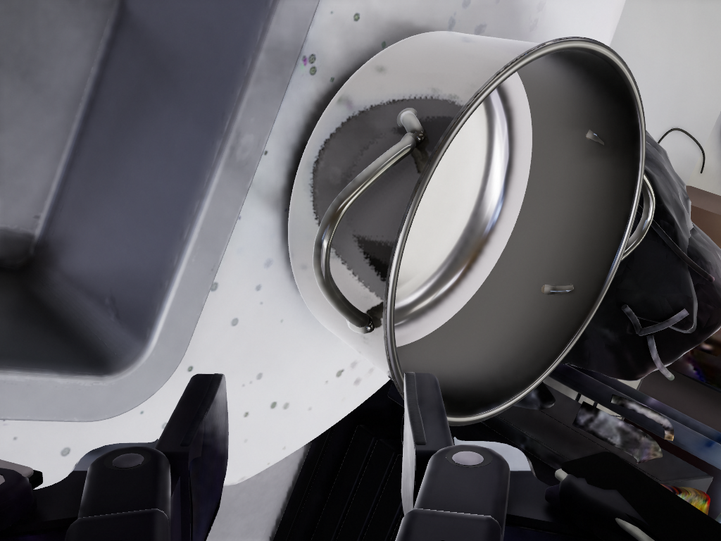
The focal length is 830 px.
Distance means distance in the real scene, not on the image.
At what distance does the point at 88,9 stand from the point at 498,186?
17.1 cm

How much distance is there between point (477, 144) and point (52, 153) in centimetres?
15.9

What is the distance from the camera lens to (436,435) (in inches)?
5.39

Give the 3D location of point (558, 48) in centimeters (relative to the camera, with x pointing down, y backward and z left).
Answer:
(-6.4, -24.1, -5.7)

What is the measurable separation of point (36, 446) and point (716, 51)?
171.7 cm

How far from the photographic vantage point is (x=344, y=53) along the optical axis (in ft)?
0.883

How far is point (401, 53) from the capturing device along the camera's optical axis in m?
0.263

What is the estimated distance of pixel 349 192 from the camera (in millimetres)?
212

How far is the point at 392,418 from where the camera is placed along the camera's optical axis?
4.338 feet

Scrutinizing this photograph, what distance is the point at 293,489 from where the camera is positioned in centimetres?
124.4

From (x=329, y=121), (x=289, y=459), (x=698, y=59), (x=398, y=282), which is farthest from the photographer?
(x=698, y=59)

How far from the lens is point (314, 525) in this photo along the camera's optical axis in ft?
4.216

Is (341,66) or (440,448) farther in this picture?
(341,66)

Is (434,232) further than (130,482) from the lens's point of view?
Yes

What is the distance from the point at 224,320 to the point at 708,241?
0.996m

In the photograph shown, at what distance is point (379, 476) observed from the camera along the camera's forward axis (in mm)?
1169

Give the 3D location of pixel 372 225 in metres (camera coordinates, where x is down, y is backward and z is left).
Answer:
(-0.013, -0.237, -0.004)
